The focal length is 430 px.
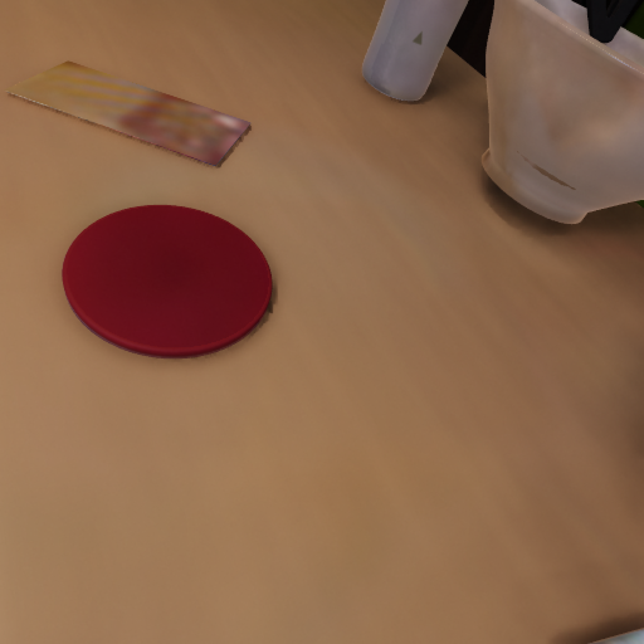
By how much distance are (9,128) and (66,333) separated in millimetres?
138

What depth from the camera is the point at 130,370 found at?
0.17 metres

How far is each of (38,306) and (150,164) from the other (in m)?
0.11

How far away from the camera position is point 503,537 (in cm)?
16.9

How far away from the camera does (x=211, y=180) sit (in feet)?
0.82

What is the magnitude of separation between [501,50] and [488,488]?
23.7 cm

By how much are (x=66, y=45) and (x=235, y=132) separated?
13.2 cm

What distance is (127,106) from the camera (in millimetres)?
264

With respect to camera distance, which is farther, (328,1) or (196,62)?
(328,1)

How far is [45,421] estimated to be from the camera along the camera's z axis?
14.5 centimetres

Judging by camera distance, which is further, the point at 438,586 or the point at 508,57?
the point at 508,57

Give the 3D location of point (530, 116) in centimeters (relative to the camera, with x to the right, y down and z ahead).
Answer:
(11.8, -11.6, 24.2)

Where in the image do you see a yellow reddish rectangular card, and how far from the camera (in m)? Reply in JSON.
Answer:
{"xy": [179, 122], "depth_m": 0.270}

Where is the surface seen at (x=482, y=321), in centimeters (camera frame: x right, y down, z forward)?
(9.2, 0.0, 24.5)

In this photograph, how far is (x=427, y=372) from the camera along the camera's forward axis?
20.9cm

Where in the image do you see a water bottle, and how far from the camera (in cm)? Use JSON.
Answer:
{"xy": [403, 74], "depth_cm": 38.0}

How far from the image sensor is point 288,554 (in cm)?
14.3

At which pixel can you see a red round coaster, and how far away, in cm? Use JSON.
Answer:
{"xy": [144, 258], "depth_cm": 19.3}

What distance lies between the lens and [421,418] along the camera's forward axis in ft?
0.63
